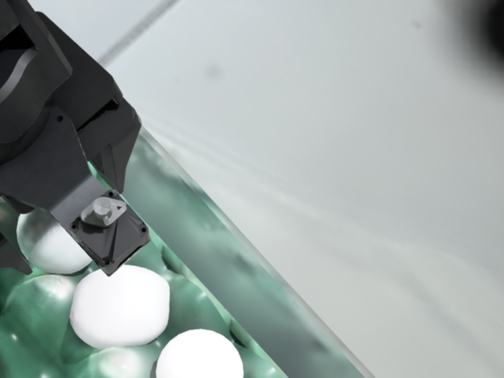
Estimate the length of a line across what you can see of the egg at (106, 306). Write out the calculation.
True span ≈ 4.9 cm
Opposite edges: (70, 310), (169, 301)
Apparent span = sqrt((169 - 70)^2 + (310 - 301)^2) = 99 px
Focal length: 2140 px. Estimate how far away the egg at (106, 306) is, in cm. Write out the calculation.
Depth = focal length * true span / apparent span = 2140 * 4.9 / 99 = 105.9 cm
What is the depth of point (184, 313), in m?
1.047
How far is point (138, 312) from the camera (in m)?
1.043
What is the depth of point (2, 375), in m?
1.050
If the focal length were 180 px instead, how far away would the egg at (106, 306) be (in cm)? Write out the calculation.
Depth = focal length * true span / apparent span = 180 * 4.9 / 99 = 8.9 cm
